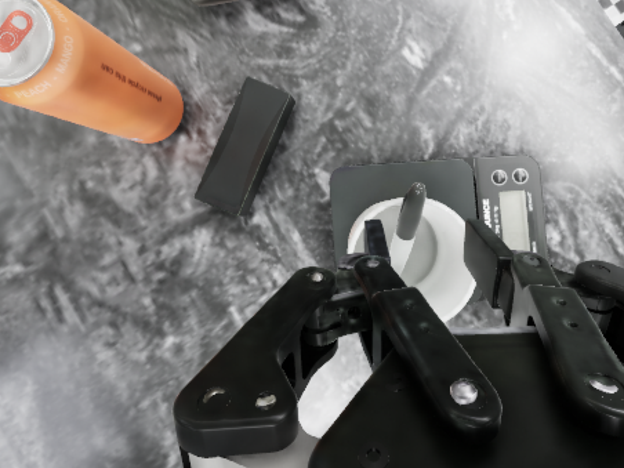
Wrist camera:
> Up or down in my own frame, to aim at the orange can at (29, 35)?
Up.
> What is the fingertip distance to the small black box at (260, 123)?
210 millimeters.
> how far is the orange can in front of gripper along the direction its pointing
67 millimeters.
